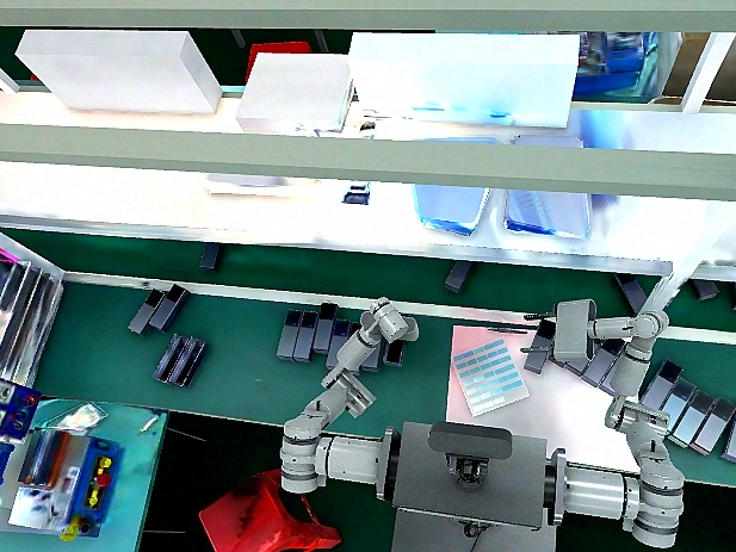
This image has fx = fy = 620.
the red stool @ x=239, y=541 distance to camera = 2.12 meters
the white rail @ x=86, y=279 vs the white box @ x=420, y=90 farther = The white rail
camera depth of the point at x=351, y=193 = 1.69 meters
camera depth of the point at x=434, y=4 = 0.85 meters
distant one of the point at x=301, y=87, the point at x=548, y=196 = The point at x=301, y=87
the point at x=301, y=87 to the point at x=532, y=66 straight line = 0.66 meters
